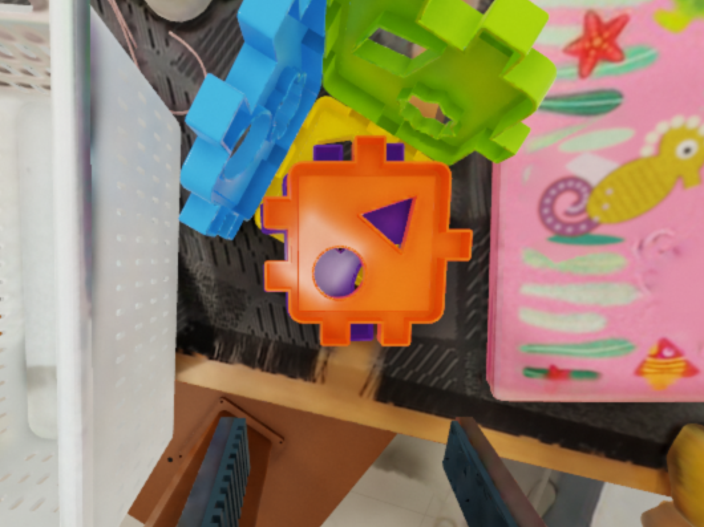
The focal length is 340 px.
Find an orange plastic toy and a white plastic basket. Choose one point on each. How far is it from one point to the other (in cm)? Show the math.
Orange plastic toy: pixel (332, 199), depth ≈ 20.6 cm
White plastic basket: pixel (63, 137), depth ≈ 11.3 cm
Difference in the image plane ≈ 9.6 cm
Depth difference = 20.6 − 11.3 = 9.3 cm
Distance = √(difference in the image plane² + depth difference²) = √(9.6² + 9.3²) = 13.4 cm
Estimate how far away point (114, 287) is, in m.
0.157
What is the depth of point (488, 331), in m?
0.247
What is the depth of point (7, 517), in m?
0.189
